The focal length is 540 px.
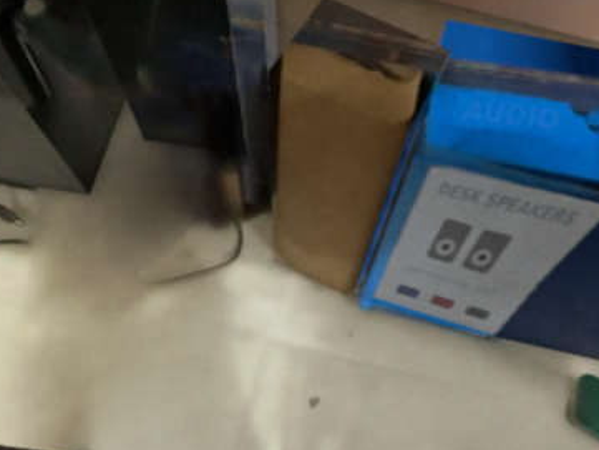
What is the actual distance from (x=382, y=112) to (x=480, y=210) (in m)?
0.143

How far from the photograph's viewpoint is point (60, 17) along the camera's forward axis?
2.118 ft

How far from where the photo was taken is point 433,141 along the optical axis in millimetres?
455

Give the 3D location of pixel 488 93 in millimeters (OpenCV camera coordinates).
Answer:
(173, -120, 459)

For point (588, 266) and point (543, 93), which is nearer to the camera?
point (543, 93)

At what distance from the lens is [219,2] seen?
53.9 centimetres

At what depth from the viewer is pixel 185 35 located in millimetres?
595

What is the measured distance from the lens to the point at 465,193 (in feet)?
1.544

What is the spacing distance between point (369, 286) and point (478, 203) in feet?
0.738

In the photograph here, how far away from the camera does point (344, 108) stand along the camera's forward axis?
42.8cm

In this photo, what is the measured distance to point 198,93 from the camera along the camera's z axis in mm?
691

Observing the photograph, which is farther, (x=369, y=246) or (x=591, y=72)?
(x=369, y=246)

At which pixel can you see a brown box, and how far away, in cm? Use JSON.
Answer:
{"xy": [367, 82], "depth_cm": 43.2}

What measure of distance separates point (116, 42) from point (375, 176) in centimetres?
34.9

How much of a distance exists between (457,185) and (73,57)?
0.502m

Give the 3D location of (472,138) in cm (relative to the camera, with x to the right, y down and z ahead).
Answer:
(15.3, -7.7, 44.9)

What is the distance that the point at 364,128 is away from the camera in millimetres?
437

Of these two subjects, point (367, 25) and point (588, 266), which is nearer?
point (367, 25)
